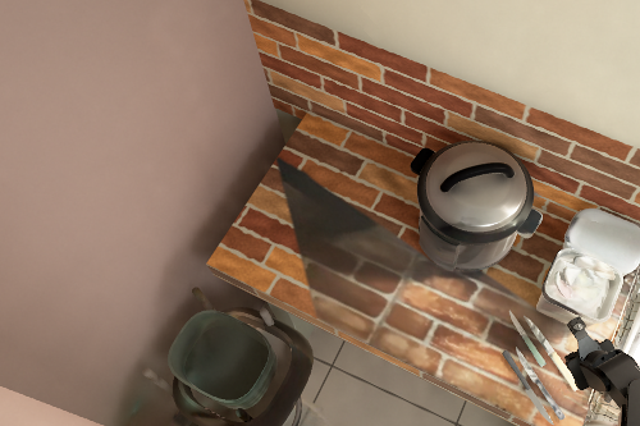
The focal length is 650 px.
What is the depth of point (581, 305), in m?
1.44
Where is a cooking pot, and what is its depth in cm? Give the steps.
Position in the image: (498, 196)
Edge pixels: (470, 140), (485, 268)
Span in the image = √((485 - 470)² + (268 - 140)²) = 129 px
True span ≈ 30.5 cm
Depth = focal length · true span / span in the image = 650 · 30.5 / 129 = 153.7 cm
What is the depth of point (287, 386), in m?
1.79
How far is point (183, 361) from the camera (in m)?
1.79
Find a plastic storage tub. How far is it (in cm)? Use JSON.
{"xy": [613, 292], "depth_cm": 143.8}
